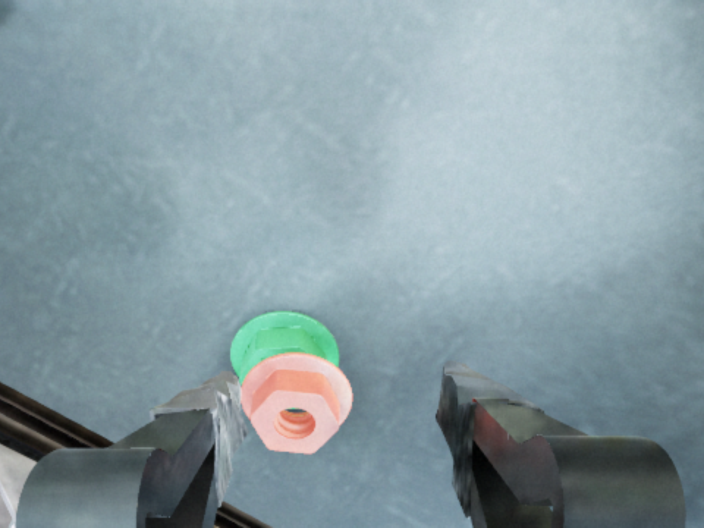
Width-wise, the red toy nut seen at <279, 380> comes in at 3.1 cm.
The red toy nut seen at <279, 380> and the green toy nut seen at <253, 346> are 1.6 cm apart.
